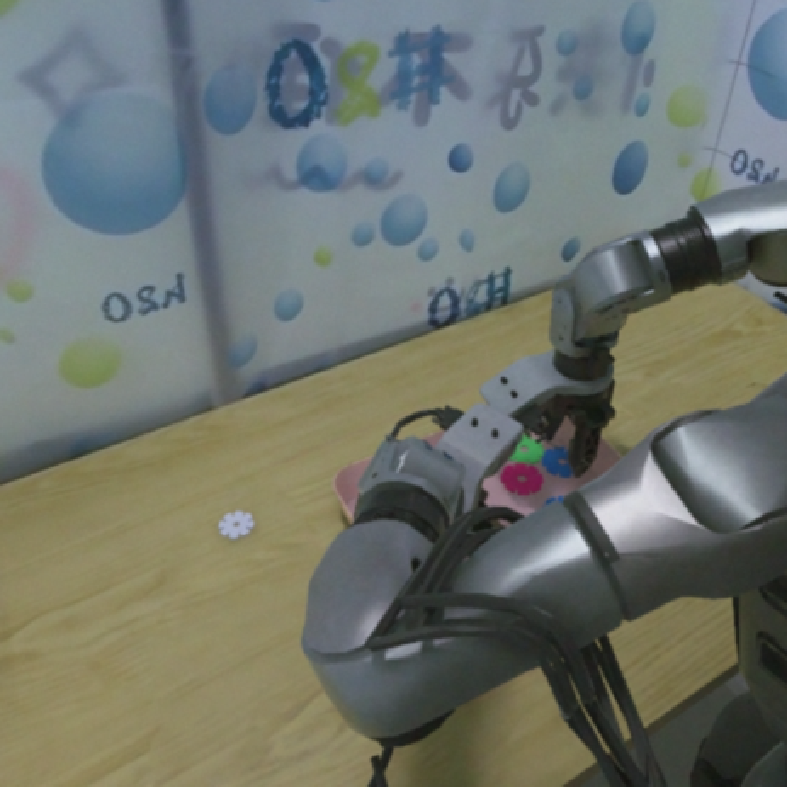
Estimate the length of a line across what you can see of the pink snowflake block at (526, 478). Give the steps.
True span ≈ 4.1 cm
Edge pixels: (501, 478), (543, 478)
Span in pixels = 543 - 501 = 42 px
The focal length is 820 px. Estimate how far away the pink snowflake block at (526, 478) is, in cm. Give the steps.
Depth = focal length * true span / span in pixels = 820 * 4.1 / 42 = 80.0 cm
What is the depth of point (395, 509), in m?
0.47
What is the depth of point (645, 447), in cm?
40.2
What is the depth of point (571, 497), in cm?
39.9
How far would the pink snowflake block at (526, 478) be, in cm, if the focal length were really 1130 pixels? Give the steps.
Depth = focal length * true span / span in pixels = 1130 * 4.1 / 42 = 110.3 cm
